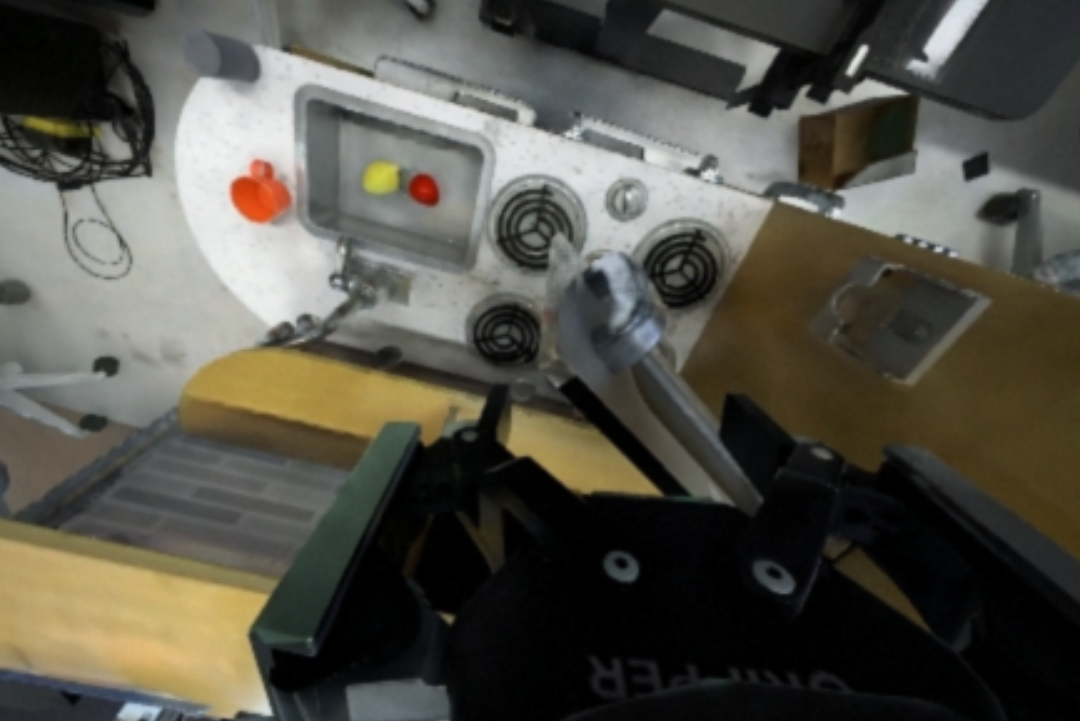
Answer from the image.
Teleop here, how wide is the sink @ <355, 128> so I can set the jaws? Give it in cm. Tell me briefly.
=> The sink @ <355, 128> is roughly 25.5cm across.
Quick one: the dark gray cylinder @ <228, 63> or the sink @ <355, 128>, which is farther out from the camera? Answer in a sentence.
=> Given the sink @ <355, 128> and the dark gray cylinder @ <228, 63>, the farther one from the lens is the sink.
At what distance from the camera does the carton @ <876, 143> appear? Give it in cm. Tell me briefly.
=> In camera coordinates, the carton @ <876, 143> has a depth of 79.6cm.
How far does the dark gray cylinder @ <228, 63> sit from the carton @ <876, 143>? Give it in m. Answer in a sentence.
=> The 3D distance between the carton @ <876, 143> and the dark gray cylinder @ <228, 63> comes to 1.131m.
